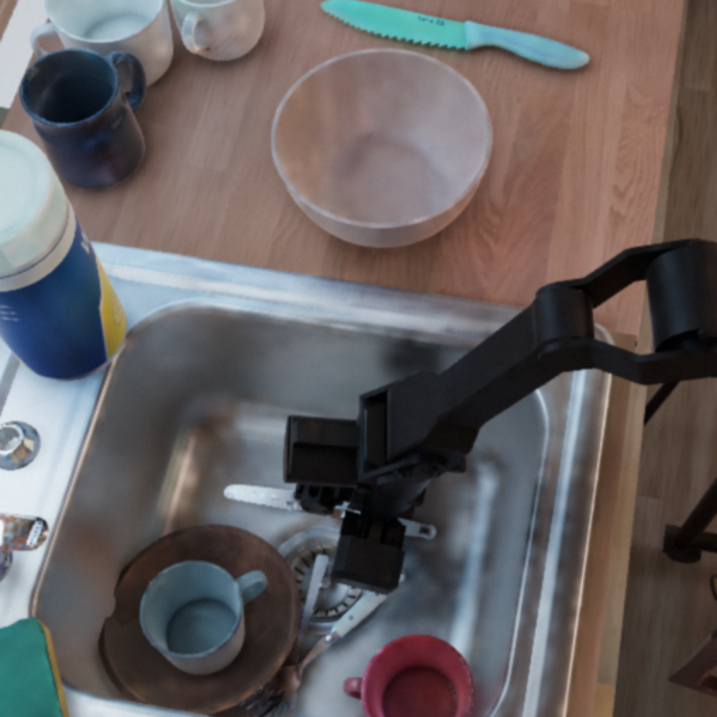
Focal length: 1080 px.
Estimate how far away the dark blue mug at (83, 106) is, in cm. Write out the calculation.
Real span ~ 12.5 cm
Opposite edges: (83, 48), (83, 188)
Span in pixels = 188 - 48 = 140 px
Distance = focal length * real span / span in pixels = 1080 * 12.5 / 140 = 96.4 cm
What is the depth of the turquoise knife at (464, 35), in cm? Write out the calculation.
Real span ~ 27.8 cm
Opposite edges: (322, 9), (589, 59)
Span in pixels = sqrt((589 - 322)**2 + (59 - 9)**2) = 272 px
Distance = focal length * real span / span in pixels = 1080 * 27.8 / 272 = 110.4 cm
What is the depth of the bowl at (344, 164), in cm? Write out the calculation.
Real span ~ 19.6 cm
Opposite edges: (284, 96), (474, 191)
Span in pixels = sqrt((474 - 284)**2 + (191 - 96)**2) = 212 px
Distance = focal length * real span / span in pixels = 1080 * 19.6 / 212 = 99.8 cm
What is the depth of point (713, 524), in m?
1.86
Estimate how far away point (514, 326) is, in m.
0.73
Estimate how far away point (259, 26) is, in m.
1.06
